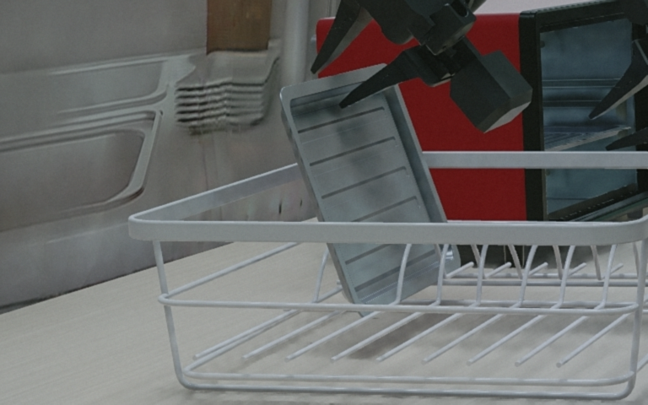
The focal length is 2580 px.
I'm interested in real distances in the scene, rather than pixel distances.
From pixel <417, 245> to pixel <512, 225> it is 0.35 meters.
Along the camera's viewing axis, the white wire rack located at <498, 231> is 1.39 meters out.
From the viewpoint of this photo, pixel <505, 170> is 1.93 meters away.
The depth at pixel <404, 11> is 1.57 meters.
